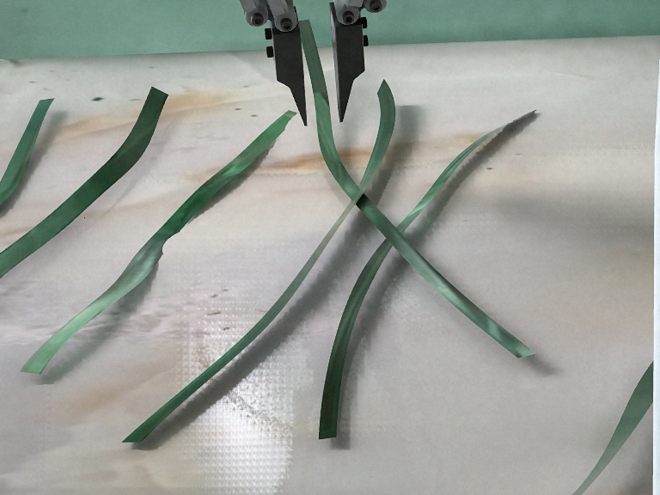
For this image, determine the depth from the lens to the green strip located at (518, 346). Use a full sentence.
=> The picture puts the green strip located at (518, 346) at a depth of 84.5 cm.
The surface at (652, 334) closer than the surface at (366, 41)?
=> Yes.
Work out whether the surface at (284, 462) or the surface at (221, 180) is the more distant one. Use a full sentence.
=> Seen from the camera, of the surface at (284, 462) and the surface at (221, 180) the further one is the surface at (221, 180).
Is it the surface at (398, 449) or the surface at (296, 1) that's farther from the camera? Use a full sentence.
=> Of the surface at (398, 449) and the surface at (296, 1), the one farther from the camera is the surface at (296, 1).
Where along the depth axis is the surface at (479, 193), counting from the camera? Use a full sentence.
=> In camera coordinates, the surface at (479, 193) has a depth of 102.6 cm.
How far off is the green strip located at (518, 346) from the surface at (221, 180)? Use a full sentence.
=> From the surface at (221, 180) to the green strip located at (518, 346) it is 26.7 cm.
